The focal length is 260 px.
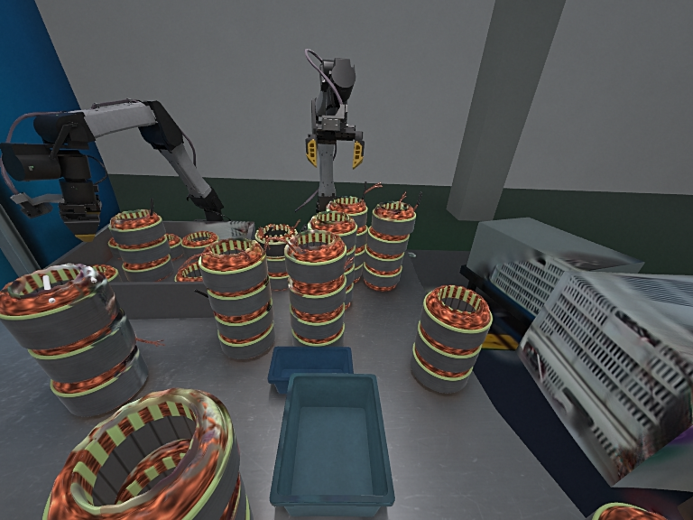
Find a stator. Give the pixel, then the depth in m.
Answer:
(189, 484), 0.171 m

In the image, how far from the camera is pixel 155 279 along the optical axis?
73.1 centimetres

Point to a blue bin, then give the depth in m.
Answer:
(309, 465), 0.382 m

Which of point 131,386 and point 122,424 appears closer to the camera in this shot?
point 122,424

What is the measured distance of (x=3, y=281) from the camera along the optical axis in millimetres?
625

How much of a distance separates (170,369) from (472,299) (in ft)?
1.934

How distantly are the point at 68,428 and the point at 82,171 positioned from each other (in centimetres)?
53.3

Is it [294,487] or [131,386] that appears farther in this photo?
[131,386]

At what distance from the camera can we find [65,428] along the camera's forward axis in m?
0.415

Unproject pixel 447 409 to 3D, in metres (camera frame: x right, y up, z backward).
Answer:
(0.179, -0.266, -0.467)

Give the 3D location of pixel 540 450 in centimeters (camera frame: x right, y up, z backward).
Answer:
(62.0, -60.6, -83.7)

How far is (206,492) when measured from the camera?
0.582 ft

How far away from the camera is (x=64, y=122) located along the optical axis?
55.7 centimetres

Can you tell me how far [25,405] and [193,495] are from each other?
0.526m

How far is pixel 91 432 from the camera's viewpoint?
0.194 meters

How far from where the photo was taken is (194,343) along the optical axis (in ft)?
1.880

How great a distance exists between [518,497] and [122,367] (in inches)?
24.87

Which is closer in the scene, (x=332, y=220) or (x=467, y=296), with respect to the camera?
(x=467, y=296)

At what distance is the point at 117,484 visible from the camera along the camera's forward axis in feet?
0.677
